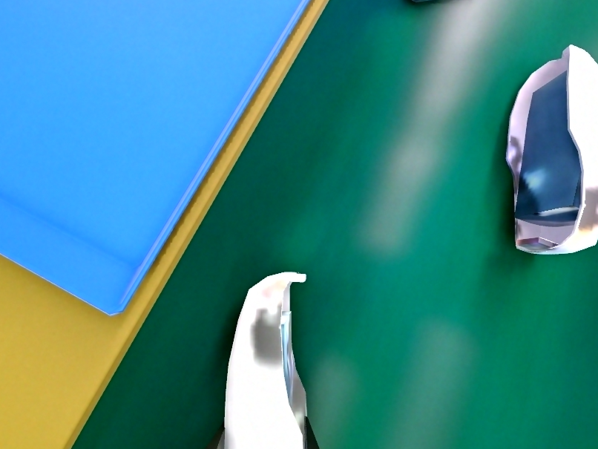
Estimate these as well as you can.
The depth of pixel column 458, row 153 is 6.5 inches.
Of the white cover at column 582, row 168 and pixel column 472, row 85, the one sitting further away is pixel column 472, row 85.
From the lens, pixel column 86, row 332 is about 5.3 inches away.
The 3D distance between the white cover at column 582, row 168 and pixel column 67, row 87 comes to 11.9 inches.
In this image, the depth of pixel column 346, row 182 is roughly 6.4 inches.
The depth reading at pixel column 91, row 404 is 5.2 inches.
